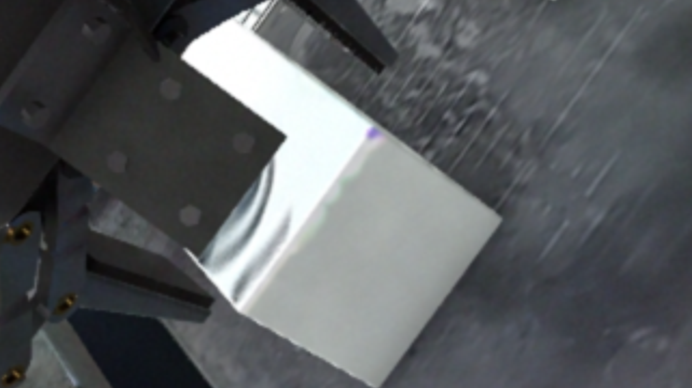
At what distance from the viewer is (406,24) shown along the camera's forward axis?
540 millimetres

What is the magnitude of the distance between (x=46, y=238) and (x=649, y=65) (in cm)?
21.1

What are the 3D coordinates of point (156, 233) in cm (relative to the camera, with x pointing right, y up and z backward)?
(-7.6, -1.6, -59.4)

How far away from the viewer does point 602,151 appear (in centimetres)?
43.8

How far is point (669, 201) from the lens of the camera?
411 millimetres

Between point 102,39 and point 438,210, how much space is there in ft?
0.66

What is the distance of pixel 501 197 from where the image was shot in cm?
46.0

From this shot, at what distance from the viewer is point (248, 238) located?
1.427 feet

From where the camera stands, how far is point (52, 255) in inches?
11.99

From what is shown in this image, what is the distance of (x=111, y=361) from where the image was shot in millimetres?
813

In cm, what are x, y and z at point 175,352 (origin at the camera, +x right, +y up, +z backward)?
(-9.7, -9.0, -84.0)

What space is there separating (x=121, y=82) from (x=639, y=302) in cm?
19.0

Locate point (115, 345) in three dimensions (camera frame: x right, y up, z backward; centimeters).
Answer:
(-12.7, -8.4, -81.4)

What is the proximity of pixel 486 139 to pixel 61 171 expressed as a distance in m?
0.22

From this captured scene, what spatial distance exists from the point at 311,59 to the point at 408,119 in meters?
0.08

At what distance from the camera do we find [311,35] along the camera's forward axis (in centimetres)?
58.2

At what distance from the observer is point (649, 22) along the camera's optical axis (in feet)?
1.48
